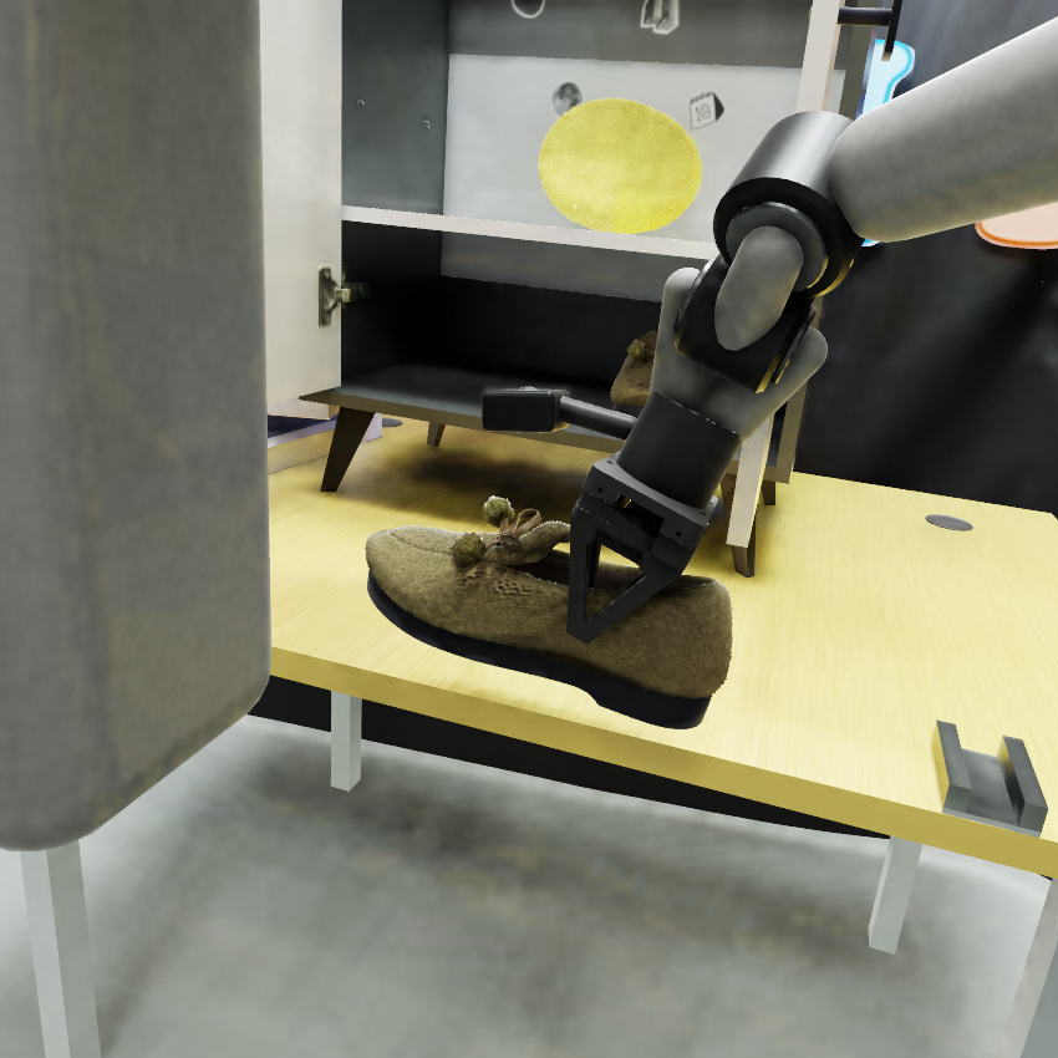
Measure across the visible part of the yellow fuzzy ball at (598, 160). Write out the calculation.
Real span ≈ 18.1 cm
Opposite edges: (542, 145), (698, 188)
Apparent span = sqrt((698 - 542)^2 + (188 - 145)^2) = 162 px
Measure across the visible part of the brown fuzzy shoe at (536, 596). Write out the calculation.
Real span ≈ 24.0 cm
Opposite edges: (368, 537), (729, 665)
Apparent span = sqrt((729 - 368)^2 + (665 - 537)^2) = 383 px
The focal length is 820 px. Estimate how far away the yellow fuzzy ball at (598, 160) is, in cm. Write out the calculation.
Distance = focal length * real span / apparent span = 820 * 18.1 / 162 = 91.6 cm
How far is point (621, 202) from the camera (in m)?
0.891
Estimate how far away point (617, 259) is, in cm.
109.5
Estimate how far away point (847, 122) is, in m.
0.351
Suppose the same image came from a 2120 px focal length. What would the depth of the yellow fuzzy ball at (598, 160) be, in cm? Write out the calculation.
Distance = focal length * real span / apparent span = 2120 * 18.1 / 162 = 236.9 cm
